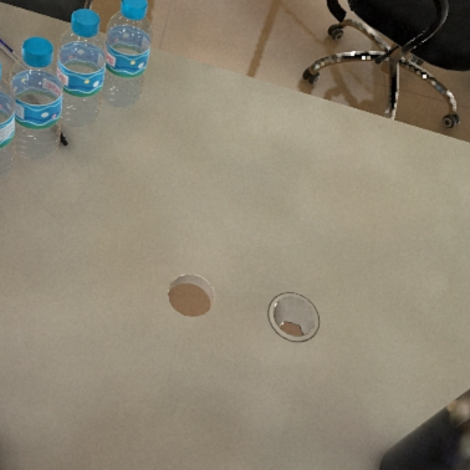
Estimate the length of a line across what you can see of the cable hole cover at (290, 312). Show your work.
Physical size ≈ 5.0 cm
Edge pixels: (274, 307), (314, 321)
Size in pixels = √((314 - 274)² + (321 - 307)²) = 42 px
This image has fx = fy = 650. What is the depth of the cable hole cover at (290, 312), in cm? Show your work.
Depth = focal length × physical size / size in pixels = 650 × 5.0 / 42 = 77.4 cm
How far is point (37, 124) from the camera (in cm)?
74.9
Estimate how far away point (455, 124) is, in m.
2.298
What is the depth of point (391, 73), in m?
2.159
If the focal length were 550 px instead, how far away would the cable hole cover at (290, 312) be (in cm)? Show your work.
Depth = focal length × physical size / size in pixels = 550 × 5.0 / 42 = 65.5 cm
